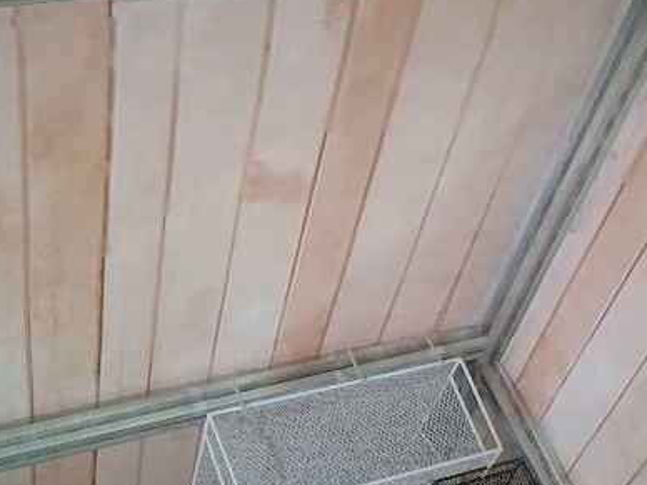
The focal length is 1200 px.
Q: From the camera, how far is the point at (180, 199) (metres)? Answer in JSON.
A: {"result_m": 1.038}
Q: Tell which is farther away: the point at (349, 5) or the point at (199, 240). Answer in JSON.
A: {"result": "point at (199, 240)"}
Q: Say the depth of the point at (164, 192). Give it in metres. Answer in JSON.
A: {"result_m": 1.024}
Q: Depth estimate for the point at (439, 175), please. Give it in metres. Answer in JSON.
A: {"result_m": 1.133}
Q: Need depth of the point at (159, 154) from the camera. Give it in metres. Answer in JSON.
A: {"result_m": 0.986}
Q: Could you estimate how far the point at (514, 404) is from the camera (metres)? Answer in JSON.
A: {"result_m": 1.377}
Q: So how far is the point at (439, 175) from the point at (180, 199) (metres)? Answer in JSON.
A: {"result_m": 0.251}
